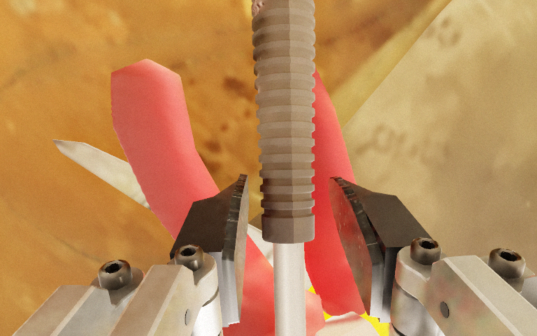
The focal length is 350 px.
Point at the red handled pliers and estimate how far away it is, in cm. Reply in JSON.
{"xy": [177, 178], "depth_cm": 13.1}
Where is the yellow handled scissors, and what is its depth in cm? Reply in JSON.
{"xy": [102, 162], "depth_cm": 15.2}
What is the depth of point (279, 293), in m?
0.129
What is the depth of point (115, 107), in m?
0.129
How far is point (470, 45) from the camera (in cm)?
15.9
